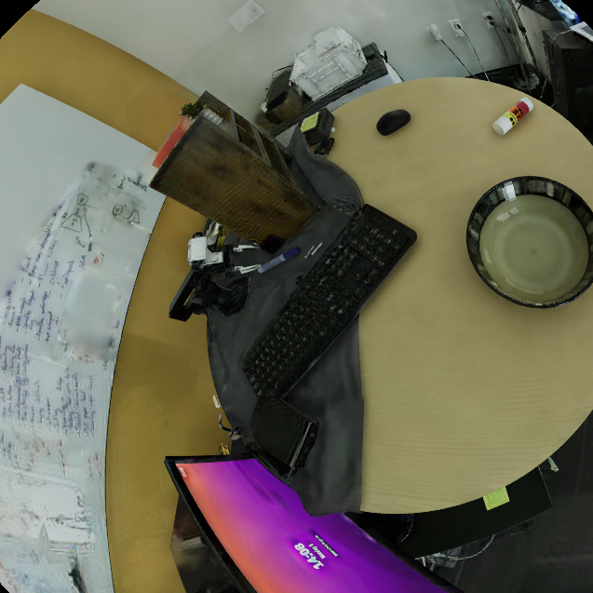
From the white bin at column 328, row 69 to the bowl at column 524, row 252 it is 51.3 in.
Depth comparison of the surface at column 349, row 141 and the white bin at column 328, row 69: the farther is the white bin at column 328, row 69.
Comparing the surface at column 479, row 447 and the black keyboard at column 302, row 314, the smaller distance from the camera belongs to the surface at column 479, row 447.
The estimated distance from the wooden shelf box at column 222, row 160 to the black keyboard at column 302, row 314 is 13.3 in.
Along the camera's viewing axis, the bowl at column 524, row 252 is 11.9 in out.
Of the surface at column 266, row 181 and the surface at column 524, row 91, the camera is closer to the surface at column 266, row 181.
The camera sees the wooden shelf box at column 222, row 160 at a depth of 19.0 in.
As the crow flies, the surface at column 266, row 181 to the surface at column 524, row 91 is 71.3 in.
